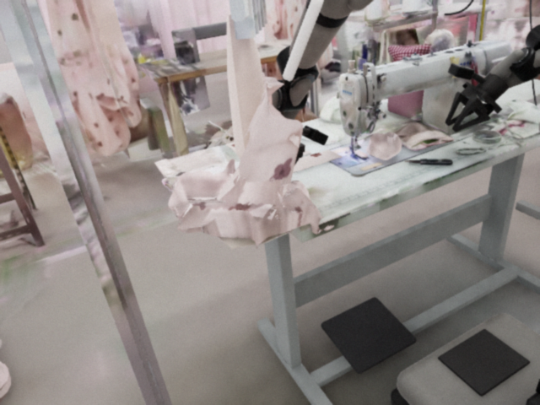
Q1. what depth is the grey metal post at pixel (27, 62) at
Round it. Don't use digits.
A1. Seventy-one centimetres

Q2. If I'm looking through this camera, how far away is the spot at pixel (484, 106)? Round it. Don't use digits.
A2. Ninety-seven centimetres

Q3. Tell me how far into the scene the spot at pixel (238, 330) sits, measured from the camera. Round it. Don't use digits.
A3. One hundred sixty-eight centimetres

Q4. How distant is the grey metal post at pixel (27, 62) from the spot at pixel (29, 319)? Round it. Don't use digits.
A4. One hundred fifty-two centimetres

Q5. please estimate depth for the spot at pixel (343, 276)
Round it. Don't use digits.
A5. One hundred forty-nine centimetres

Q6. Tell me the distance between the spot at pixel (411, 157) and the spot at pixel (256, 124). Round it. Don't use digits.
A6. Fifty-nine centimetres

